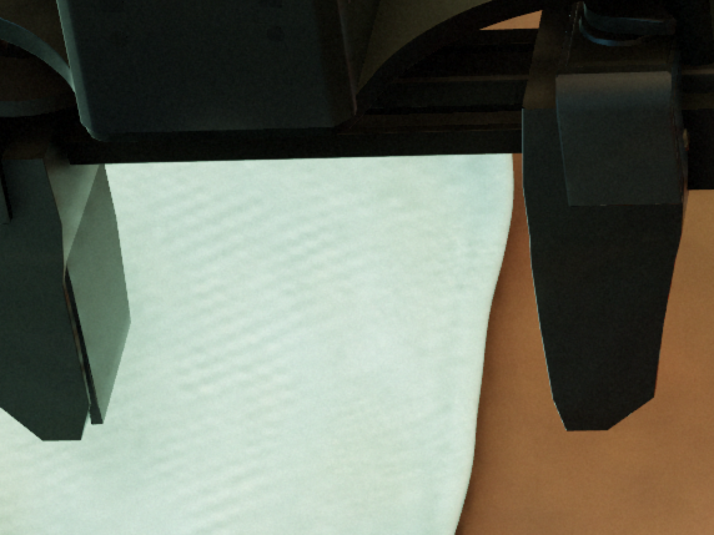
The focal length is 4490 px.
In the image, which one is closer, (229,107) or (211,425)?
(229,107)

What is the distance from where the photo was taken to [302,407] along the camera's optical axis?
0.552 m

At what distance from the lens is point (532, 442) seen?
1.814 feet

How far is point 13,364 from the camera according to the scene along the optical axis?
0.508m

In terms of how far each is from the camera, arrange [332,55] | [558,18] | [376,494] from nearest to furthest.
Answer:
[332,55] → [558,18] → [376,494]

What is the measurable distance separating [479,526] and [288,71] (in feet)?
0.366

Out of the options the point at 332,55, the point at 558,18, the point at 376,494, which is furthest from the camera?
the point at 376,494

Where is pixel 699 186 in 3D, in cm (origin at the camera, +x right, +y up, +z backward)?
(3.7, 0.9, -48.3)

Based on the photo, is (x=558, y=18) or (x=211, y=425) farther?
(x=211, y=425)

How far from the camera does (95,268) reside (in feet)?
1.678

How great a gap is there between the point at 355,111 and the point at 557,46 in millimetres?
39

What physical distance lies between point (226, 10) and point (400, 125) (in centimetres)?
5.0

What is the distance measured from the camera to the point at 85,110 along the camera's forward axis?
0.455 meters

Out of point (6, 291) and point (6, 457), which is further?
point (6, 457)

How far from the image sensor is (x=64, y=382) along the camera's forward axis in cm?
51.0

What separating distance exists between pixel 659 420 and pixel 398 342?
3.4 centimetres

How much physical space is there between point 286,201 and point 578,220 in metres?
0.095

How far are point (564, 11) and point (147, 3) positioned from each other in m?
0.062

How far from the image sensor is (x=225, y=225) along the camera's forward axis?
0.570 metres

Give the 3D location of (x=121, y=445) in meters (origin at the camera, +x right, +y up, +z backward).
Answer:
(-0.029, -0.022, -0.549)

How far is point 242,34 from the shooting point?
0.446m

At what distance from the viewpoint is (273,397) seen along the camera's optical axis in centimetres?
55.3

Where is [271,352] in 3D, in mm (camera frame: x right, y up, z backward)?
(-11, -11, -558)
